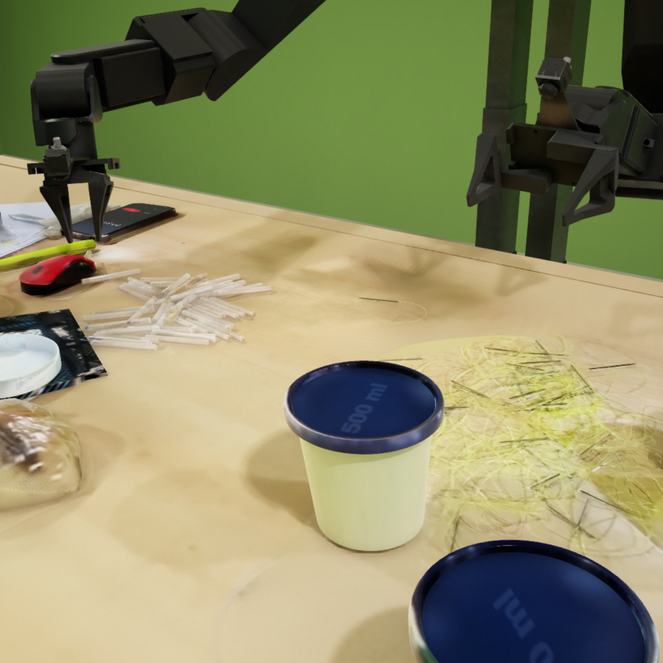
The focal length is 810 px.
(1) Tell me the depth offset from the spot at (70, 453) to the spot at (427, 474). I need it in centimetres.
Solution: approx. -8.6 cm
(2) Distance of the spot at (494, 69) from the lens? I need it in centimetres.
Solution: approx. 131.1 cm
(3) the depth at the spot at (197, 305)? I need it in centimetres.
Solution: approx. 91.2 cm
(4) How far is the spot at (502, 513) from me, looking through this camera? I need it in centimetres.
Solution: approx. 57.5 cm
